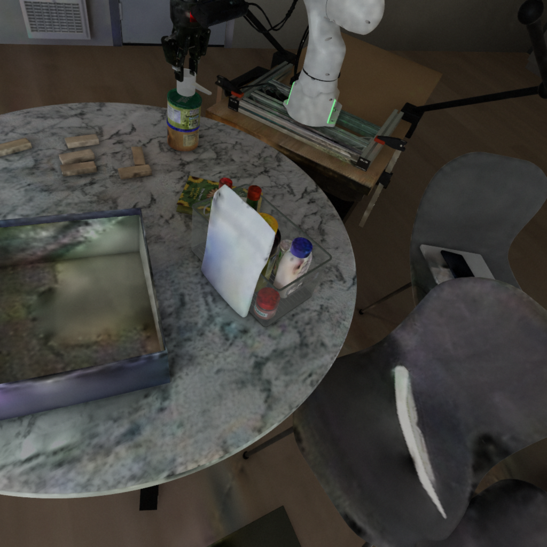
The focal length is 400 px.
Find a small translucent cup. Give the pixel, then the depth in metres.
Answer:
(189, 87), 0.970 metres

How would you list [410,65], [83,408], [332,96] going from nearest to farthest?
1. [83,408]
2. [332,96]
3. [410,65]

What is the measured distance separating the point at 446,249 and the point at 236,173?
2.794 feet

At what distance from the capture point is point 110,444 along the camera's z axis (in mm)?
590

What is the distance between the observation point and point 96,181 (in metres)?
0.94

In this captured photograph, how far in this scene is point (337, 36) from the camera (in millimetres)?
1121

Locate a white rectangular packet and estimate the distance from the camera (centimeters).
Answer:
(228, 247), 70.9 centimeters

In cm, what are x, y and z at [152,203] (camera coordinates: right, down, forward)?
(-28.2, -16.3, 92.9)

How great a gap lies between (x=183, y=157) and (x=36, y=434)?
0.74 meters

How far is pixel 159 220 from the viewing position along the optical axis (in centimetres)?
89.8

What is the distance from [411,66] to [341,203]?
2.437ft

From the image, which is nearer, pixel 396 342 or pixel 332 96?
pixel 396 342

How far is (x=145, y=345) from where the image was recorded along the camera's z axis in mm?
697

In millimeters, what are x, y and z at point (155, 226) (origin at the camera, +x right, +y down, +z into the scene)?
(-262, -104, 885)

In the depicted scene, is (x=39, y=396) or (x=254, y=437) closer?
(x=39, y=396)

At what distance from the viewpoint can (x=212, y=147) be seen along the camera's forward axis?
111.8 centimetres

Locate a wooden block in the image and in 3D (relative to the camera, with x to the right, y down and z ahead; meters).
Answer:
(128, 174), at (-0.349, -0.238, 0.958)

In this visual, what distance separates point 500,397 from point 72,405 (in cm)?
92.6

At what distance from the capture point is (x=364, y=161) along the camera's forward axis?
1222 millimetres

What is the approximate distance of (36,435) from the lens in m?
0.58
